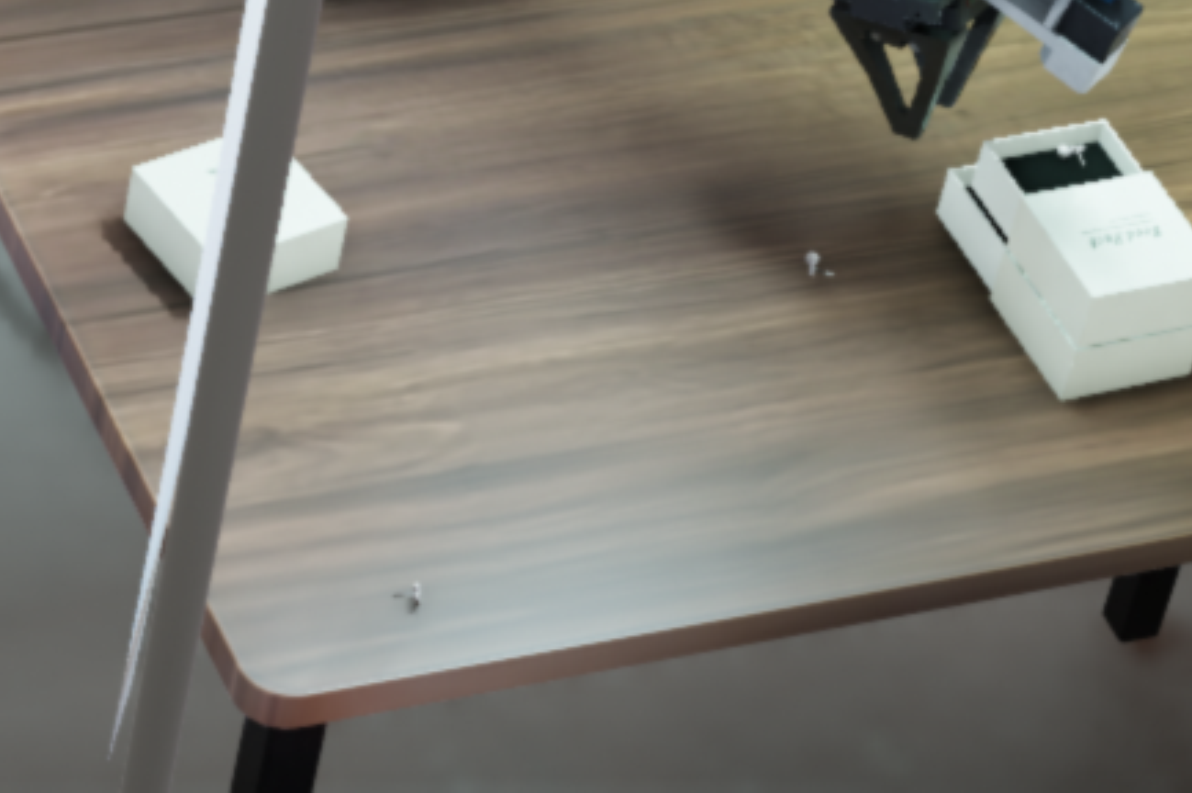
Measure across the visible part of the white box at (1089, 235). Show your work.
Real size ≈ 8.6 cm
Endpoints: (1028, 278), (1161, 185)
Apparent size = √((1161 - 1028)² + (278 - 185)²) = 162 px
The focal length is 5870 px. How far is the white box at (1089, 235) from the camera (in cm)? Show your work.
Depth = focal length × real size / apparent size = 5870 × 8.6 / 162 = 311.6 cm
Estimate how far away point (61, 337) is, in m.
2.861
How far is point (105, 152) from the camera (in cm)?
295.9
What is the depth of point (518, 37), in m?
3.094
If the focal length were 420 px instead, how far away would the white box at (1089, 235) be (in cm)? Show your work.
Depth = focal length × real size / apparent size = 420 × 8.6 / 162 = 22.3 cm
